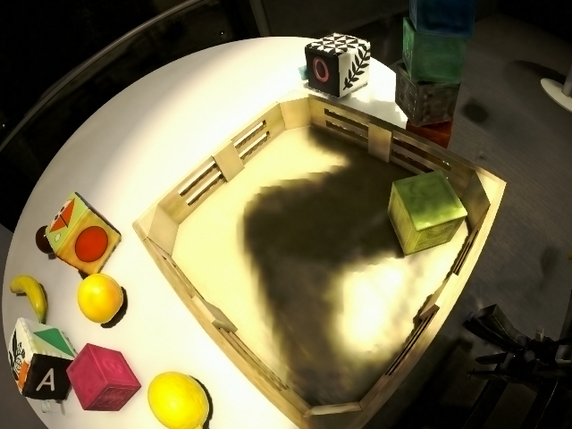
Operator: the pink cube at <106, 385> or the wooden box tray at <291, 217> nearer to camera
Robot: pink cube
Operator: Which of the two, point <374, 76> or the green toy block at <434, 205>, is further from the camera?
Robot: point <374, 76>
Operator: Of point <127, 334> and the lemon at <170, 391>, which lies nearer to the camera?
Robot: lemon at <170, 391>
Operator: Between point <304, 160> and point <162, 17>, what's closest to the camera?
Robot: point <304, 160>
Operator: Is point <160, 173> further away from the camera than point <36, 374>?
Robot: yes
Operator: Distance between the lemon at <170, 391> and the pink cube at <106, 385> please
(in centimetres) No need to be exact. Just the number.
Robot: 7
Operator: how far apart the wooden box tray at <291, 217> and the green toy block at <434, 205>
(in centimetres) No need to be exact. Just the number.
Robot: 15
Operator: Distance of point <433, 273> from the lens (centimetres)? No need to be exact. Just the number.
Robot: 22
